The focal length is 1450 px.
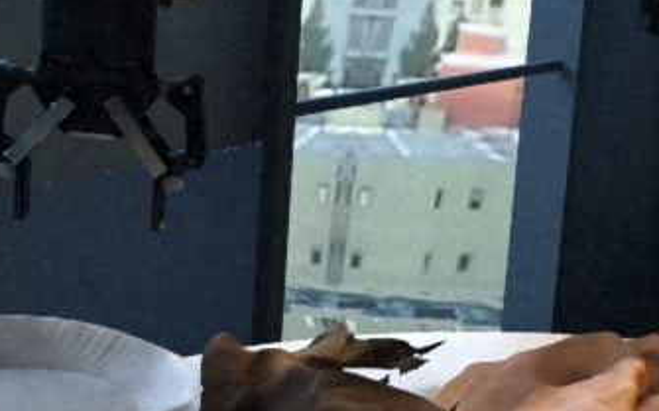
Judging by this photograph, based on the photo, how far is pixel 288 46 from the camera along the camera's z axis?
2885 millimetres

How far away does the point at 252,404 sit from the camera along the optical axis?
0.833m

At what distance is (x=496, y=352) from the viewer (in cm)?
103.8

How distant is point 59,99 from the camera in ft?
3.040

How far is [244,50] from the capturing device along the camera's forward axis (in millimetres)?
2830

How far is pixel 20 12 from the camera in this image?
229.3cm

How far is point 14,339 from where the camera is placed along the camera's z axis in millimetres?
951

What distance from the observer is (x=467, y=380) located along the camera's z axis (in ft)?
2.923
